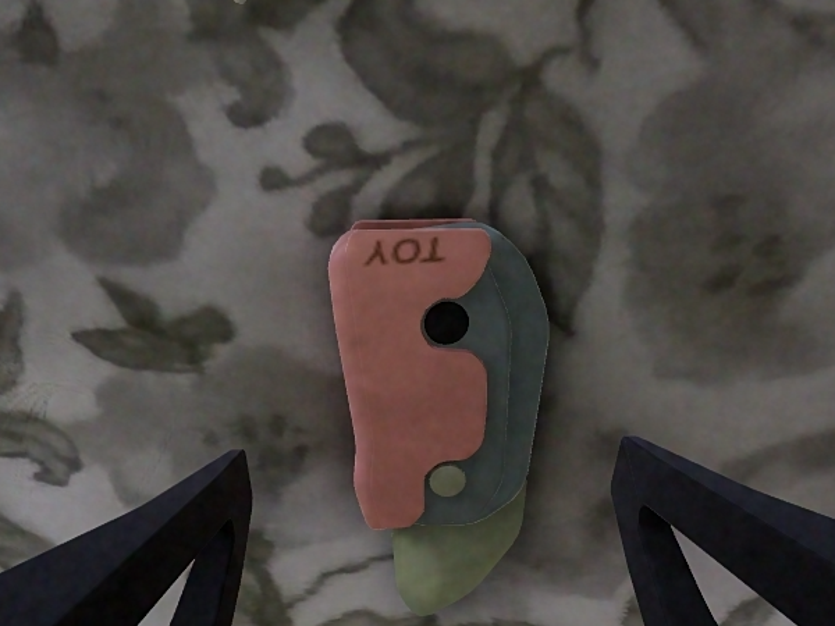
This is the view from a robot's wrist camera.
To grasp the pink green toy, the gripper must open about 1.7 inches.
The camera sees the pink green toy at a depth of 5.2 inches.
